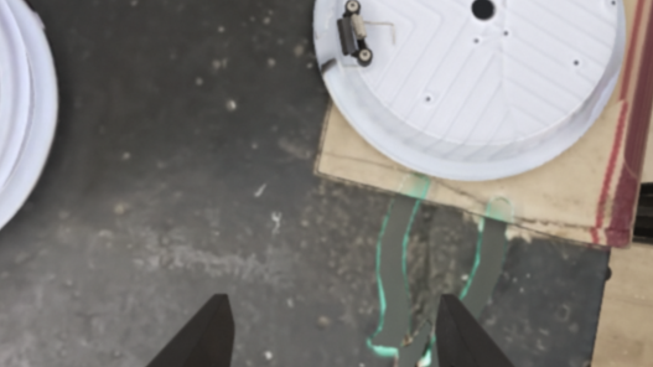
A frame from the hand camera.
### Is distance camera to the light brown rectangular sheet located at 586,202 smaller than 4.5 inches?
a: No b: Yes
a

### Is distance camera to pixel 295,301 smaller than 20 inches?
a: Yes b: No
a

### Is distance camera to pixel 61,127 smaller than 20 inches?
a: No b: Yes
b

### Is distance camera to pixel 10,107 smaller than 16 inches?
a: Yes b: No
a

